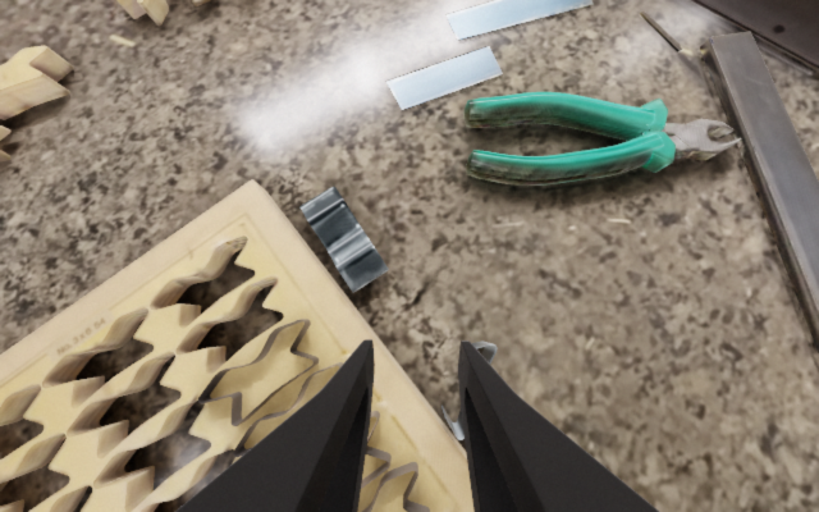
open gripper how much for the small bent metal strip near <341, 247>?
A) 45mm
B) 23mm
B
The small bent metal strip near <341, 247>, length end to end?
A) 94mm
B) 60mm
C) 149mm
B
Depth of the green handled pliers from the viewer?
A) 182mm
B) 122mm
A
